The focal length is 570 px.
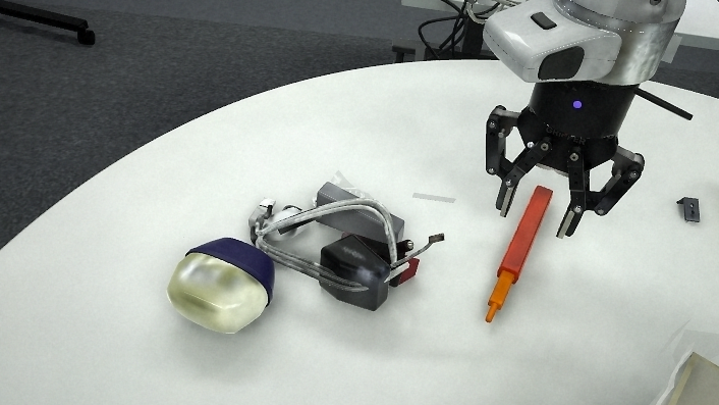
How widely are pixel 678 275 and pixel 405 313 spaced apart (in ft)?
0.91

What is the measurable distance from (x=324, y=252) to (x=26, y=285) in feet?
0.78

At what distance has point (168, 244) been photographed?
517 millimetres

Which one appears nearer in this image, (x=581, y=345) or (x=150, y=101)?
(x=581, y=345)

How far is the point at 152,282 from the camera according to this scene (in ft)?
1.59

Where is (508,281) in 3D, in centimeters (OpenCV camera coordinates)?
(13.3, 7.0, 49.8)

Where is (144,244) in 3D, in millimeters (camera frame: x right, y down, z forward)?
(-189, 37, 515)

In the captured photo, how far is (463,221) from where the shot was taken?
0.57 meters

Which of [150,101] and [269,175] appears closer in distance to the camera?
[269,175]

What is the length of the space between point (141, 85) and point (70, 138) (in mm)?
340

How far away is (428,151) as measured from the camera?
653mm

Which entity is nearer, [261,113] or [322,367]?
[322,367]

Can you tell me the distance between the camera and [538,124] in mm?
466

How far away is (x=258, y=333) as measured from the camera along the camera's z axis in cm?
45.5

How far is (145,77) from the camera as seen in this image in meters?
2.05

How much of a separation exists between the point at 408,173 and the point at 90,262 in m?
0.32

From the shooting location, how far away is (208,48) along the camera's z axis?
2.24m
